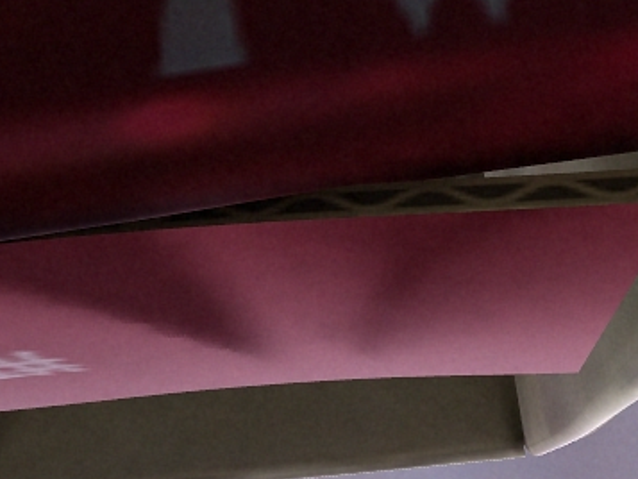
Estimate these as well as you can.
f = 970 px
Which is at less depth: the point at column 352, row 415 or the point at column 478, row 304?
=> The point at column 478, row 304.
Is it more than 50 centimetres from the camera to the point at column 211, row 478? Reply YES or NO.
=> NO.
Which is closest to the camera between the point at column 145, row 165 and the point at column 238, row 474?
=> The point at column 145, row 165.
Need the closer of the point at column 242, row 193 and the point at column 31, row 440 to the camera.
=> The point at column 242, row 193.
